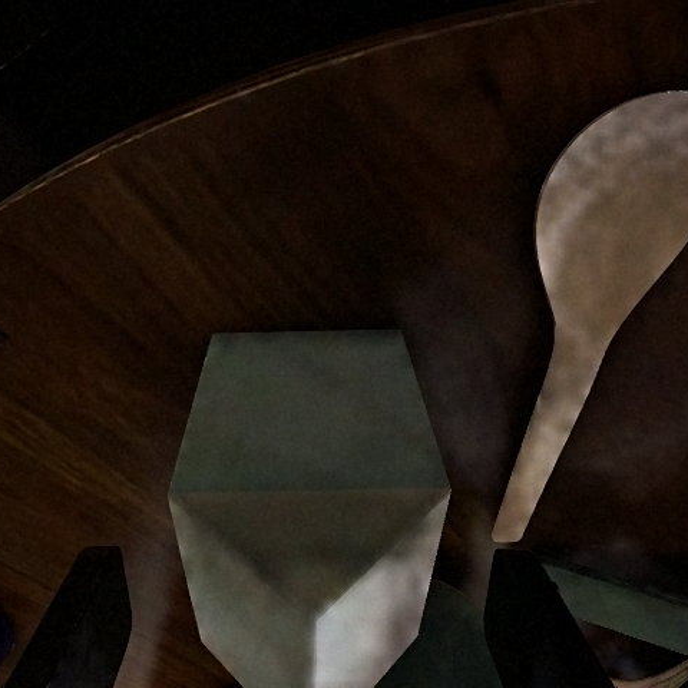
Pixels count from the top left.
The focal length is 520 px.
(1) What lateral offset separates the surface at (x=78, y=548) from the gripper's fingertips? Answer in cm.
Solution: The lateral offset of the surface at (x=78, y=548) from the gripper fingertips is 8.2 centimeters to the left.
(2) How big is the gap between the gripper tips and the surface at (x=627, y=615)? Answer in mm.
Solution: The distance from the fingertips to the surface at (x=627, y=615) is 145 millimeters.
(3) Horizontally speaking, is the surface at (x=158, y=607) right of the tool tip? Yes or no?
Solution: no
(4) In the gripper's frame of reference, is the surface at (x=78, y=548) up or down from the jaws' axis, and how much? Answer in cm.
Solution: The TCP, moving up or down in the end effector's frame to center on the surface at (x=78, y=548), needs to go 5.7 centimeters down.
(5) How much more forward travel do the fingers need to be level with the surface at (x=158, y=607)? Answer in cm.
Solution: The forward offset of the surface at (x=158, y=607) from the gripper's fingertips along the gripper's pointing direction is 7.7 centimeters.
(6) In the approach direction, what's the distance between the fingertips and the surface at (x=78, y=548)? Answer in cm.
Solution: For the fingertips to be even with the surface at (x=78, y=548), the arm must advance 6.7 centimeters.
